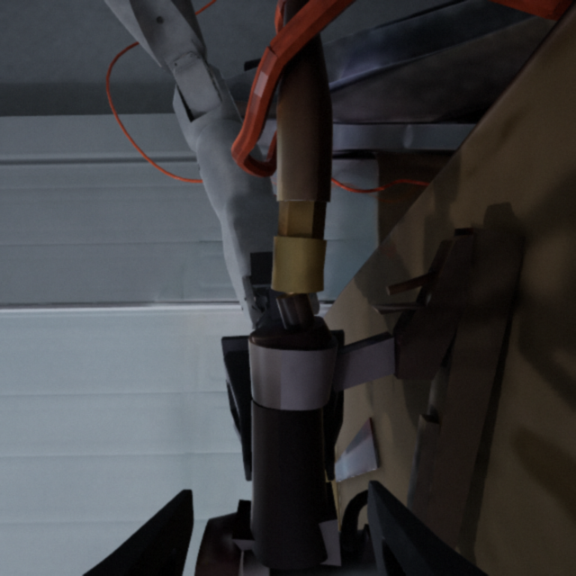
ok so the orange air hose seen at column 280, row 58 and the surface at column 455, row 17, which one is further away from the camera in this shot surface at column 455, row 17
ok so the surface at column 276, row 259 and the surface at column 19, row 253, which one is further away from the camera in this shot surface at column 19, row 253
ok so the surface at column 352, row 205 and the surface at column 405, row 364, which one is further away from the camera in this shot surface at column 352, row 205
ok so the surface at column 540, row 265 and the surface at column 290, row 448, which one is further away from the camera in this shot surface at column 290, row 448
